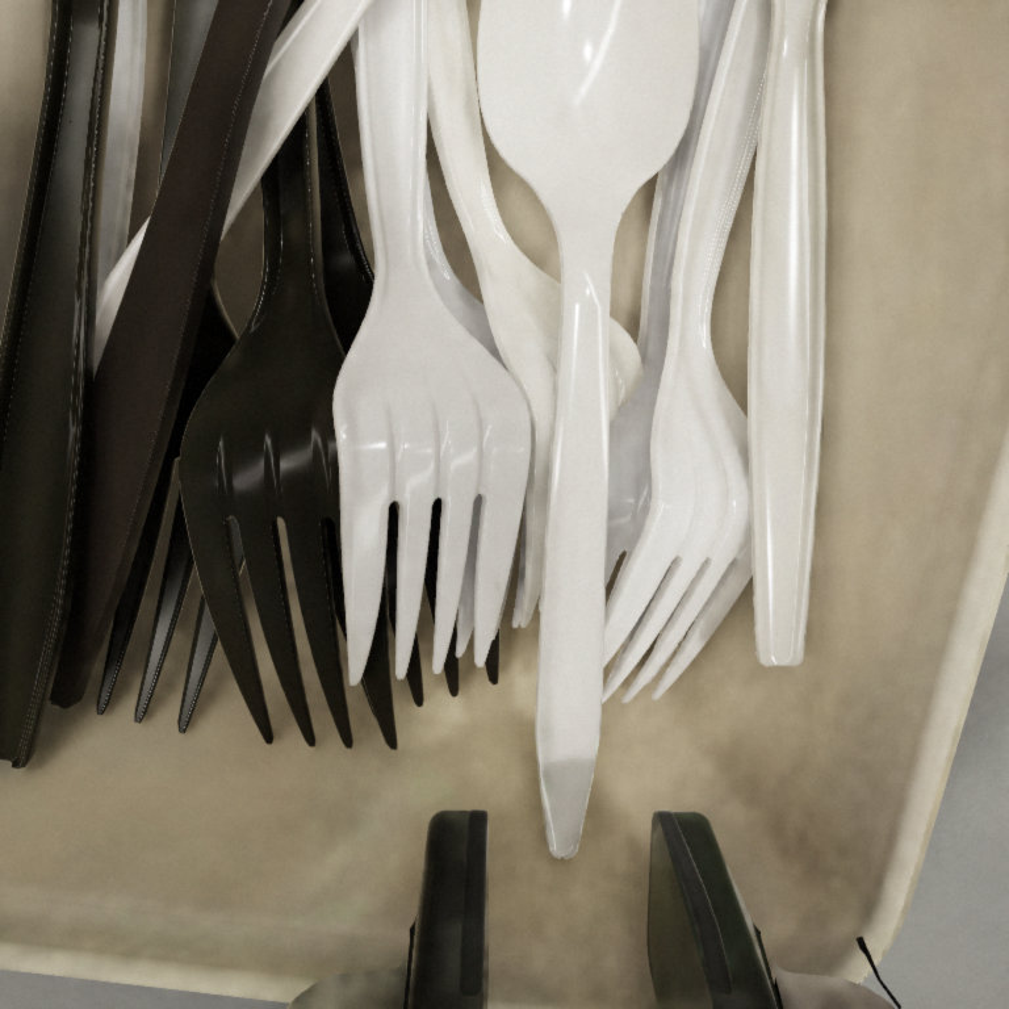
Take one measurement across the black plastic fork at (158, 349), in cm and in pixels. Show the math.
Physical span ≈ 1.2 cm
Opposite edges: (109, 336), (190, 358)
Span in the image = sqrt((190 - 109)^2 + (358 - 336)^2) = 84 px
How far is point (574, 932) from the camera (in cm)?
14.0
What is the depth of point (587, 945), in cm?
13.9
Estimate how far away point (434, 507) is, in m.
0.144
